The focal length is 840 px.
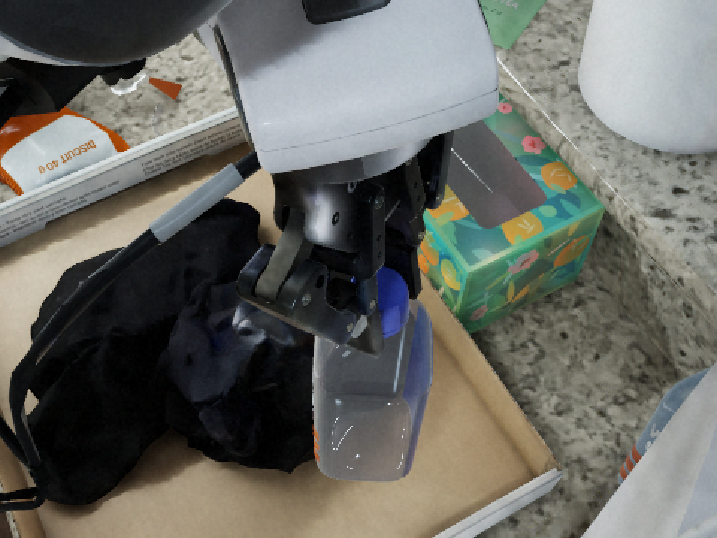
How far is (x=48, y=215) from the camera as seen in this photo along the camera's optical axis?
2.327ft

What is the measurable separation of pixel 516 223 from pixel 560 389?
0.132 metres

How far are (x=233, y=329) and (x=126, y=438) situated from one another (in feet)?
0.345

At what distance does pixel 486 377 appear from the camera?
0.602 m

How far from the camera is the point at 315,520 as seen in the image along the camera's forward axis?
0.574 meters

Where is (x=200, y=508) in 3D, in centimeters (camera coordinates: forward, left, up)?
(58.1, 10.9, -16.6)

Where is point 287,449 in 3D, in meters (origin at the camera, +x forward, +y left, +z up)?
(0.572, 0.048, -0.122)

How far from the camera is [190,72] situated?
822mm

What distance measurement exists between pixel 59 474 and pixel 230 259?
19.3cm

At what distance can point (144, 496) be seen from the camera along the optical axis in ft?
1.924

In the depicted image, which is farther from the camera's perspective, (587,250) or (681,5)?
(587,250)

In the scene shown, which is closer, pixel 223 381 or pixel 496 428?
pixel 223 381

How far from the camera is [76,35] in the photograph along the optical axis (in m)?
0.138

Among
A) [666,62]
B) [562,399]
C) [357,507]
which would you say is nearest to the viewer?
[666,62]

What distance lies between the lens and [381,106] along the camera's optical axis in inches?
7.90

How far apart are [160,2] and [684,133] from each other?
513 mm

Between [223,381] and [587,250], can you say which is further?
[587,250]

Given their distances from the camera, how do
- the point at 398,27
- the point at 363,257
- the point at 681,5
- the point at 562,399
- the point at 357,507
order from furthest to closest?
1. the point at 562,399
2. the point at 357,507
3. the point at 681,5
4. the point at 363,257
5. the point at 398,27

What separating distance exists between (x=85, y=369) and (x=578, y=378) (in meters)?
0.356

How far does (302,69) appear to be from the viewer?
0.666 ft

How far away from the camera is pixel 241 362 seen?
1.868 feet

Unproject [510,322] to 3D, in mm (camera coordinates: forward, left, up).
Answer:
(661, -119, -42)

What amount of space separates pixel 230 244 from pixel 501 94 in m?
0.243
